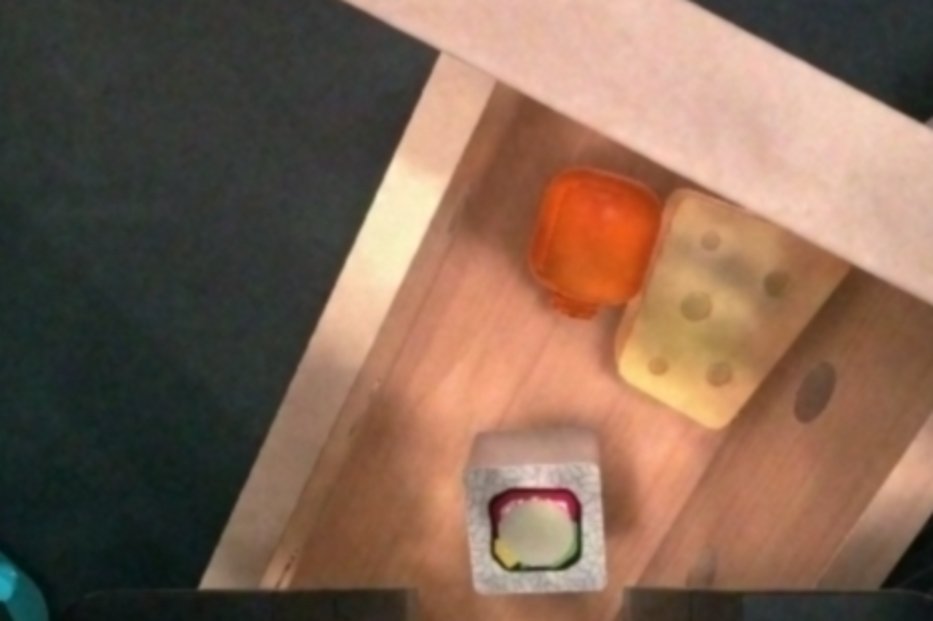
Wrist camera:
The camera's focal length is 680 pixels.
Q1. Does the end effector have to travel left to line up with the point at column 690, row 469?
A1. No.

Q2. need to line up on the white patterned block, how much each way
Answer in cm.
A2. Right: 0.6 centimetres, up: 2.3 centimetres.

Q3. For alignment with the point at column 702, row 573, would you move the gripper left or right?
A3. Right.

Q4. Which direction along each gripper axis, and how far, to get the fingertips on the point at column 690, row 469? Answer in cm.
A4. Right: 4.8 centimetres, up: 2.1 centimetres, forward: 4.1 centimetres.

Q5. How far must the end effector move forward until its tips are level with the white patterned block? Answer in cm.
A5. 2.1 centimetres.

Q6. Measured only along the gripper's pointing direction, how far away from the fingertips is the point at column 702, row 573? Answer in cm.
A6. 2.4 centimetres.

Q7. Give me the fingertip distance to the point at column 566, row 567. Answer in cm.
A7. 3.1 centimetres.

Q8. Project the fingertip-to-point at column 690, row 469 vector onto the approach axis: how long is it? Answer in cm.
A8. 4.1 centimetres.

